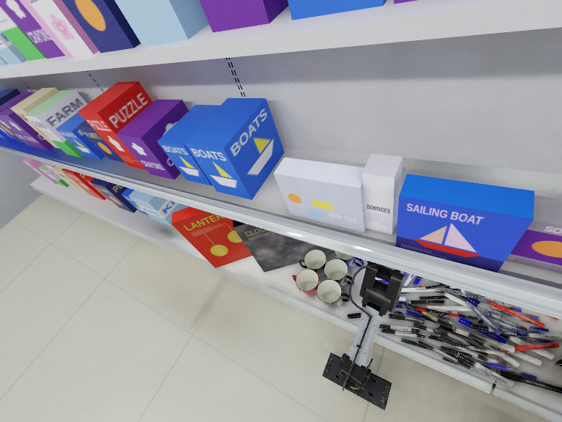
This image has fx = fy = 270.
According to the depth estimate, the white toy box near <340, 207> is 26.0 inches from the camera.
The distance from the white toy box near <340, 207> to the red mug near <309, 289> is 22.9 inches.
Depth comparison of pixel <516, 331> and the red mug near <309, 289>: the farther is the red mug near <309, 289>.
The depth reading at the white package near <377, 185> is 22.2 inches.
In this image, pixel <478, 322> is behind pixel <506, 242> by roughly 16.5 inches.
